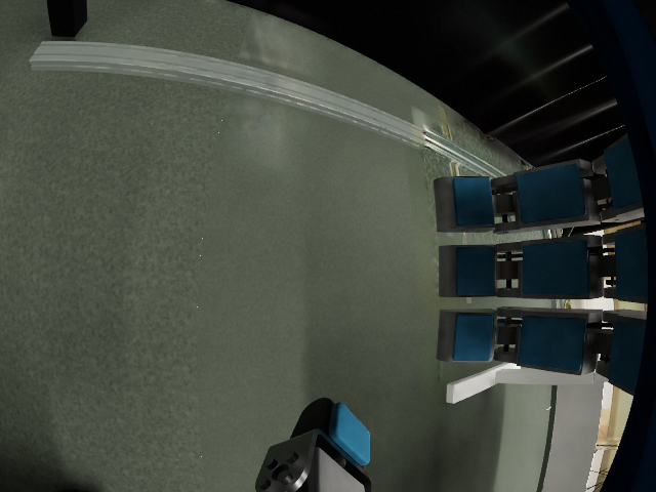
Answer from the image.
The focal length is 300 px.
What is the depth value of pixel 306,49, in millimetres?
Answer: Roughly 721 millimetres from the viewpoint.
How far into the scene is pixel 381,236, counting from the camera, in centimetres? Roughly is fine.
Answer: Its depth is about 70 centimetres.
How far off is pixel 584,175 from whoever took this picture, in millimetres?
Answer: 97 millimetres.
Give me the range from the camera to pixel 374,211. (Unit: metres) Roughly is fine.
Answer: Maybe 0.70 metres.
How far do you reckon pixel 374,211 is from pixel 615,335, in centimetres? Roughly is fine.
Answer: The distance is about 64 centimetres.
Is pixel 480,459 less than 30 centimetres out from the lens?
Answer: No.
